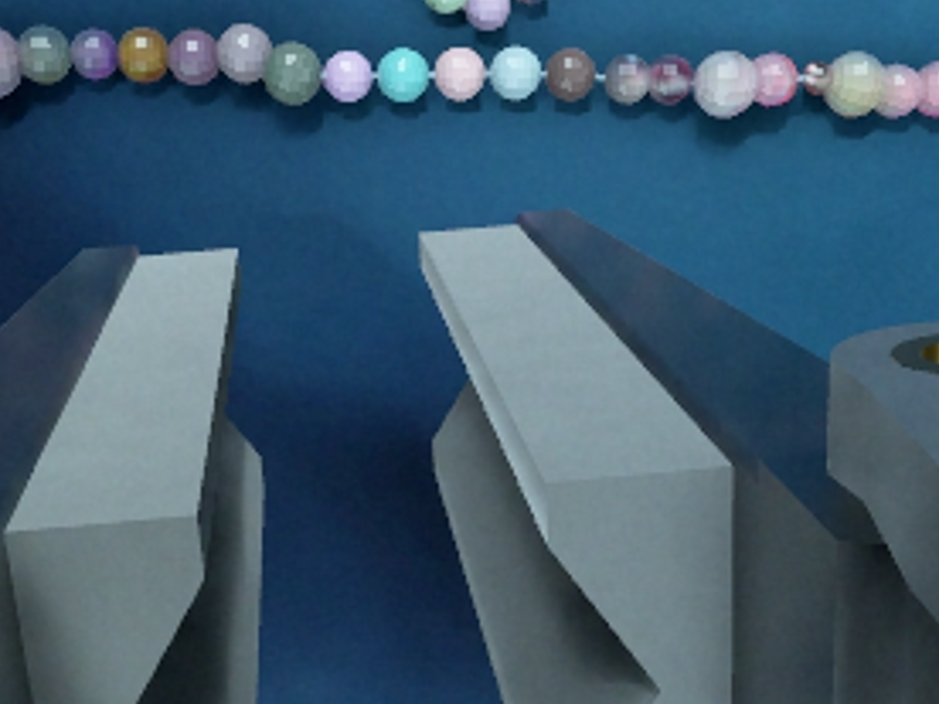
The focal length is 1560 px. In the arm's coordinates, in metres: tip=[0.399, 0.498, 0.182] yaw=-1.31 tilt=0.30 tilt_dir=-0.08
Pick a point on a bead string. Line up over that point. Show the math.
Bead string: pixel (743, 83)
Spot straight below the gripper: (249, 406)
Gap right in the image: about 0.082 m
Gap up in the image: about 0.043 m
Image right, in the arm's axes = (cos(yaw), sin(yaw)) = (cos(-1.31), sin(-1.31)) = (0.258, -0.966)
Image up, in the arm's axes = (-sin(yaw), cos(yaw)) = (0.966, 0.258)
Move = gap right * image right + gap up * image up = 0.082 * (0.258, -0.966) + 0.043 * (0.966, 0.258) = (0.063, -0.068) m
New position = tip + move = (0.399, 0.498) + (0.063, -0.068) = (0.462, 0.430) m
Distance to move = sqrt(0.063^2 + (-0.068)^2) = 0.093 m
Lined up to begin with (within 0.02 m)? 0.093 >= 0.02, so no
